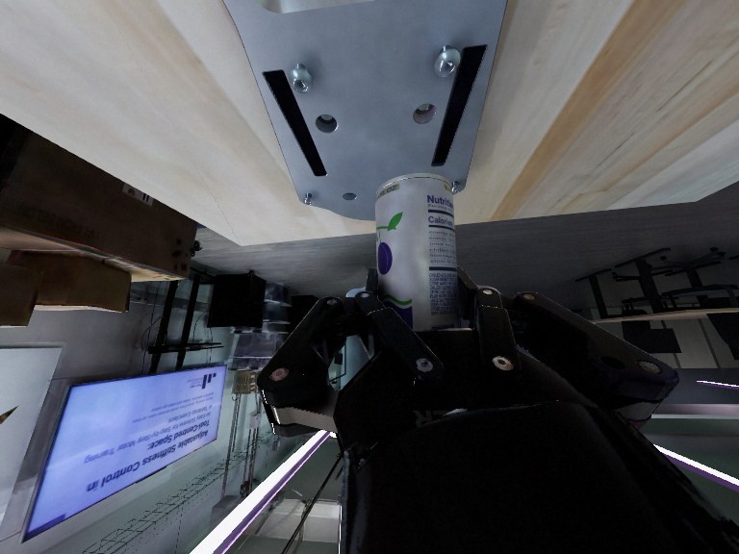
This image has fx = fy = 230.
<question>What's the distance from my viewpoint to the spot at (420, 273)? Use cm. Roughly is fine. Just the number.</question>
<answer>13</answer>
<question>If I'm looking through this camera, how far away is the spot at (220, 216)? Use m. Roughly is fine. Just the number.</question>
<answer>0.34</answer>
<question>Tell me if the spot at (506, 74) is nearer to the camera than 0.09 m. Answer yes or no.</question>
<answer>No</answer>
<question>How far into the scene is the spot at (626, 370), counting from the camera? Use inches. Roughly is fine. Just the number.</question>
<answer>3</answer>
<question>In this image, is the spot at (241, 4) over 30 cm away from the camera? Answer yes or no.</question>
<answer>No</answer>
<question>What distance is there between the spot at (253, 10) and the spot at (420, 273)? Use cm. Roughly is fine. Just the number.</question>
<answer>15</answer>
